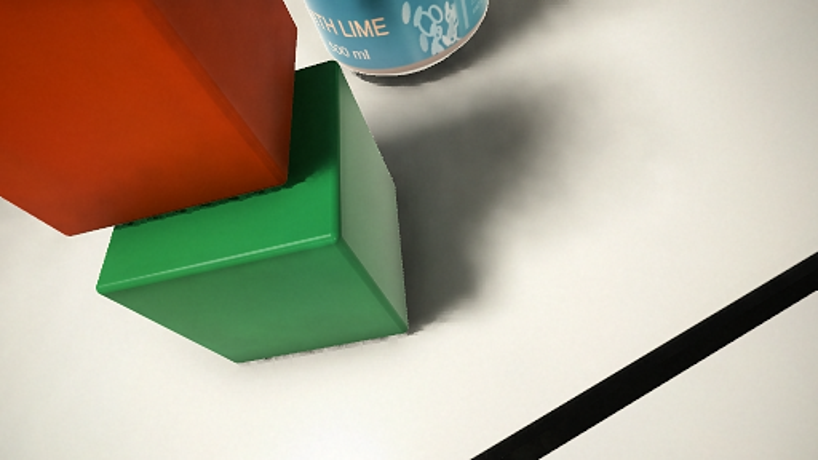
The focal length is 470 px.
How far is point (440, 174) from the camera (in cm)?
14.6
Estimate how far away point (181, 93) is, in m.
0.069
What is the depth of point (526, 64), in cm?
16.2
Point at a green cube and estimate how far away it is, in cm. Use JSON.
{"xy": [245, 275], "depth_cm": 8.8}
